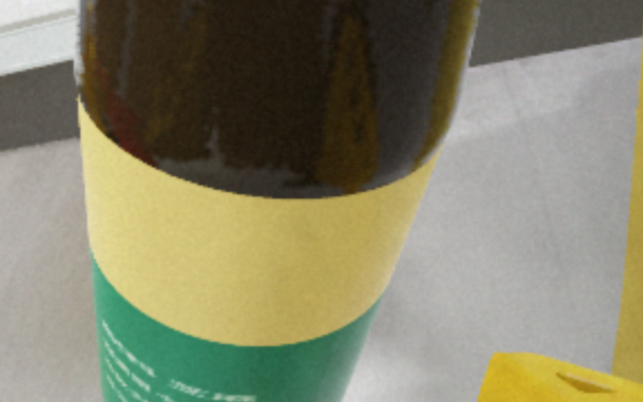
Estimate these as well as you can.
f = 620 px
> Please estimate how far the dark glass bottle @ (208, 117) lies from the surface at (639, 224).
(A) 9.1 cm
(B) 39.2 cm
(C) 18.9 cm
C
> How far would I have to move to get from the surface at (333, 21) to the surface at (382, 237) in a straight line?
(A) 3.9 cm
(B) 2.3 cm
(C) 6.6 cm
(D) 11.1 cm
A
> Which is farther from the spot the photo was taken from, the dark glass bottle @ (208, 117) or the surface at (235, 338)?
(A) the surface at (235, 338)
(B) the dark glass bottle @ (208, 117)
A
> which one is more distant the surface at (333, 21) or the surface at (382, 237)
(A) the surface at (333, 21)
(B) the surface at (382, 237)
B
> How far into the scene is the surface at (639, 224), counting from the camera?
(A) 41.1 cm
(B) 12.0 cm
(C) 22.2 cm
C
